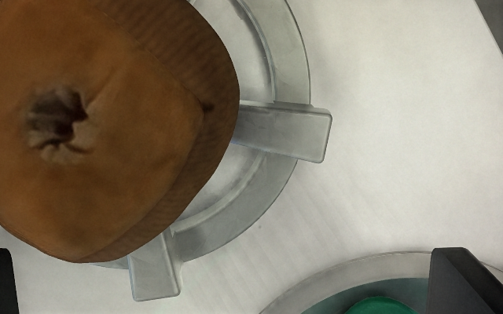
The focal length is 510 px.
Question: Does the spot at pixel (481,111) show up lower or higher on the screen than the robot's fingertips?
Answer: Higher.

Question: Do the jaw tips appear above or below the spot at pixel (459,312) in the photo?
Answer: Above.

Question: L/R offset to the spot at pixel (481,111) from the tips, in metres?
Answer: Right by 0.095 metres.

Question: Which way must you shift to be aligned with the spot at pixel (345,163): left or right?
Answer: Right.

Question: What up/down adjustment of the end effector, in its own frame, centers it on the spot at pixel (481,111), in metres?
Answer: Up by 0.021 metres.

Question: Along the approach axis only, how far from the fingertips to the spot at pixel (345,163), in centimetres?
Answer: 8.2 centimetres.

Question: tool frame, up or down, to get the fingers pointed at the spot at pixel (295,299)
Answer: Down.

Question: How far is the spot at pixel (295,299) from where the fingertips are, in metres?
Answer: 0.100 metres.

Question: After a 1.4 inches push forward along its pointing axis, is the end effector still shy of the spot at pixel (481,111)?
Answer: Yes.

